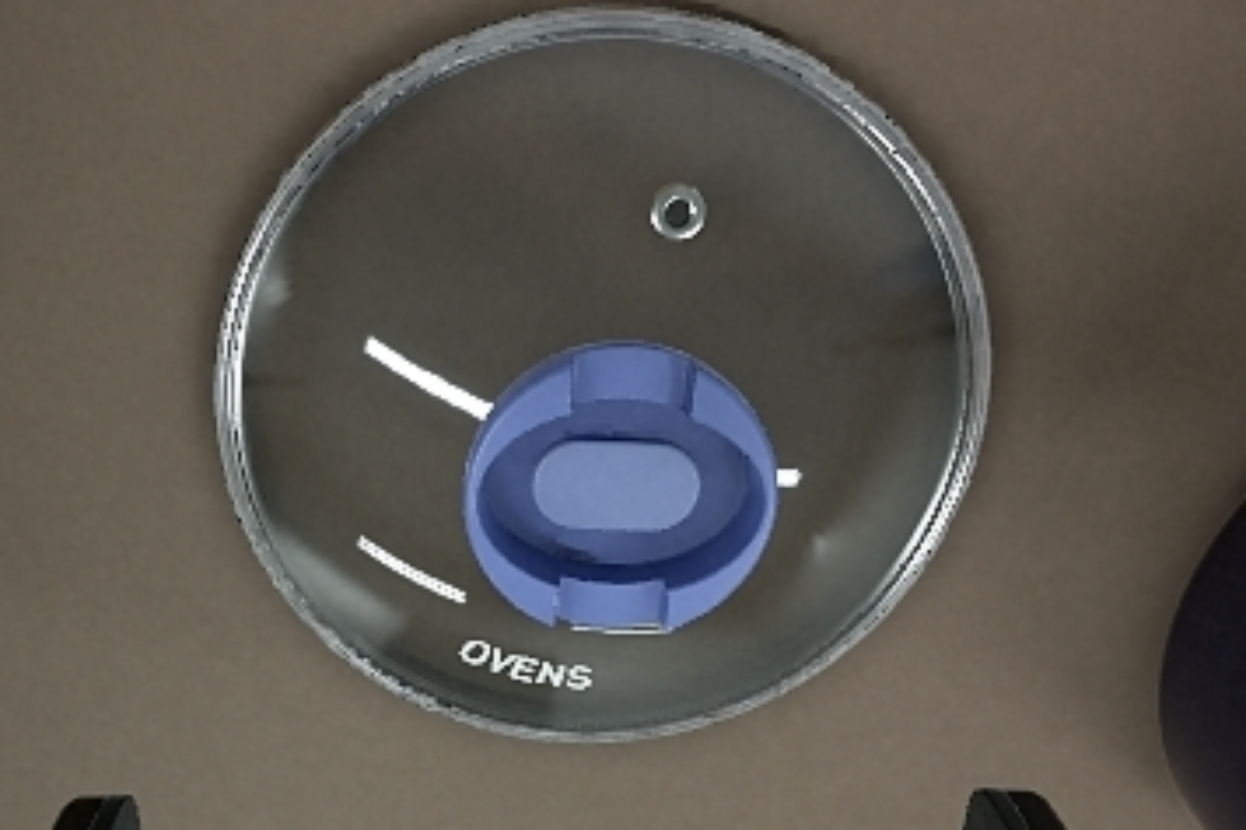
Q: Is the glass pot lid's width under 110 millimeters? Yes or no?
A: no
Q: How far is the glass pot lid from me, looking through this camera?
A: 205 millimeters
